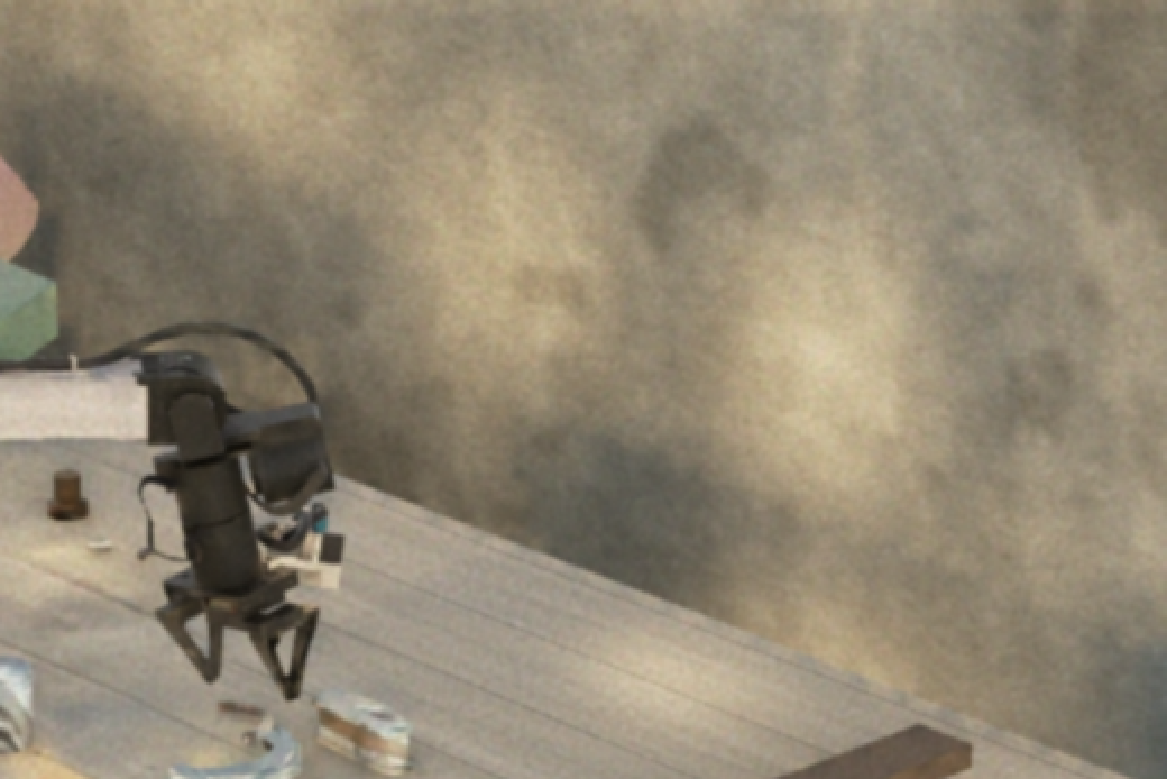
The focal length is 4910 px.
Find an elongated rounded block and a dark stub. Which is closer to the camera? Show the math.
Elongated rounded block: at (351, 715), depth ≈ 409.4 cm
Dark stub: at (59, 510), depth ≈ 462.8 cm
Compare the depths: 409.4 < 462.8
Closer to the camera: elongated rounded block
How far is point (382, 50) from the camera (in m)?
5.598
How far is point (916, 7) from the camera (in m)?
4.950
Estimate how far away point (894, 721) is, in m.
4.163
